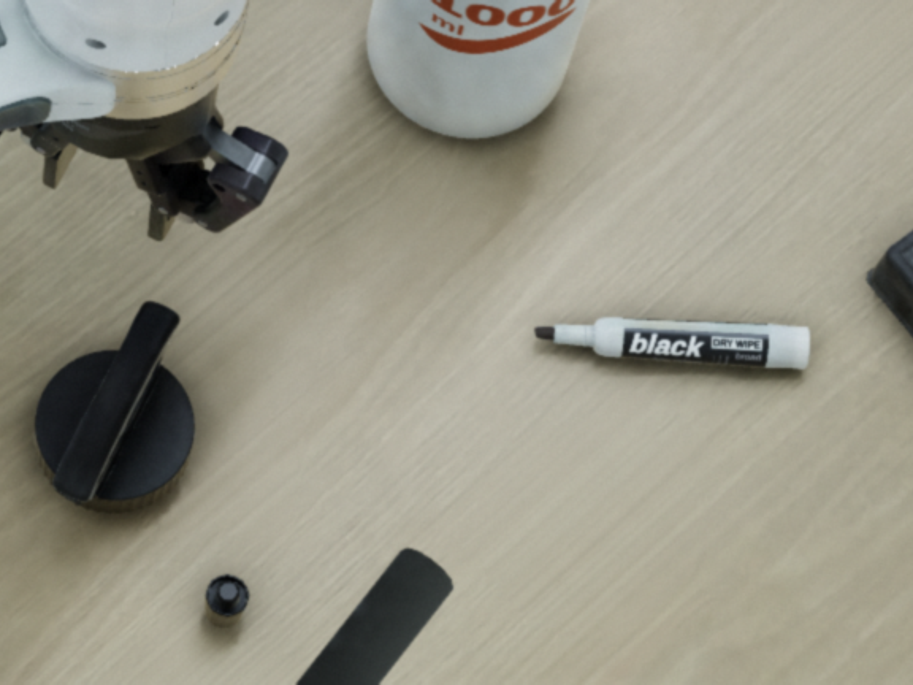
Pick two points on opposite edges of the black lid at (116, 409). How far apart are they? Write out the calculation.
Physical size ≈ 6.6 cm
Opposite edges: (35, 421), (189, 399)
Size in pixels = √((189 − 35)² + (421 − 399)²) = 156 px
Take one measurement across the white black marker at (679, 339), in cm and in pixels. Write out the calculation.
Physical size ≈ 12.0 cm
Opposite edges: (534, 331), (809, 348)
Size in pixels = √((809 − 534)² + (348 − 331)²) = 276 px
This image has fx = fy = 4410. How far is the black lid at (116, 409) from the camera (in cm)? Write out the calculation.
Distance from the camera = focal length × physical size / size in pixels = 4410 × 6.6 / 156 = 186.6 cm
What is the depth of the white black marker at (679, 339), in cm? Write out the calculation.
Distance from the camera = focal length × physical size / size in pixels = 4410 × 12.0 / 276 = 191.7 cm
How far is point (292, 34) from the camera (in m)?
1.961
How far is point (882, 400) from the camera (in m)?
1.928
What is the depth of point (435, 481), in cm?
189.7
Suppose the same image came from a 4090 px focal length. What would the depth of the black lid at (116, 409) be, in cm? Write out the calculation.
Distance from the camera = focal length × physical size / size in pixels = 4090 × 6.6 / 156 = 173.0 cm
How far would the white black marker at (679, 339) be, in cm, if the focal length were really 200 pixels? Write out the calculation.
Distance from the camera = focal length × physical size / size in pixels = 200 × 12.0 / 276 = 8.7 cm
